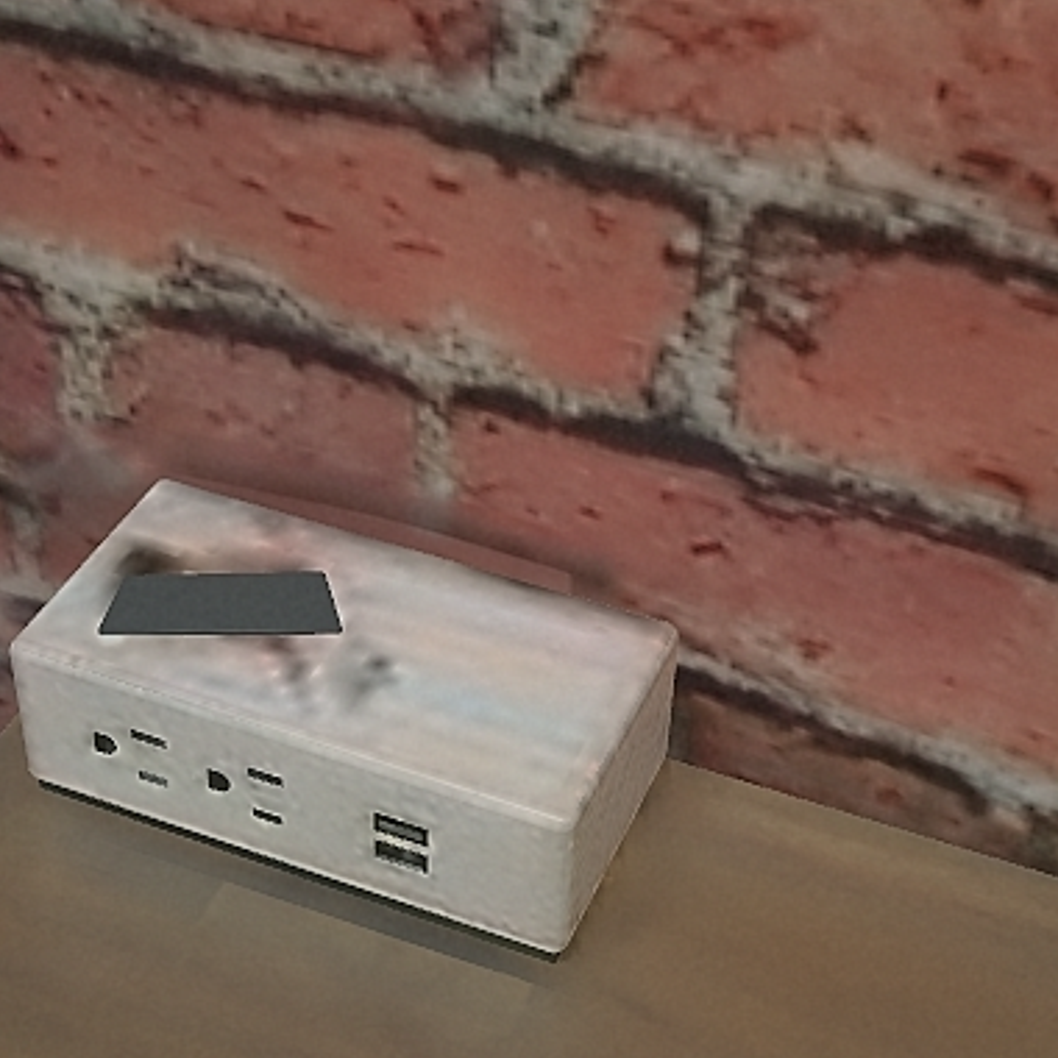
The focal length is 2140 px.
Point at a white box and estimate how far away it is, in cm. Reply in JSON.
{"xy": [547, 703], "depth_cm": 47.5}
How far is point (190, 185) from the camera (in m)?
0.50
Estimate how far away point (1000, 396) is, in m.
0.44
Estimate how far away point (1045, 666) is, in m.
0.48
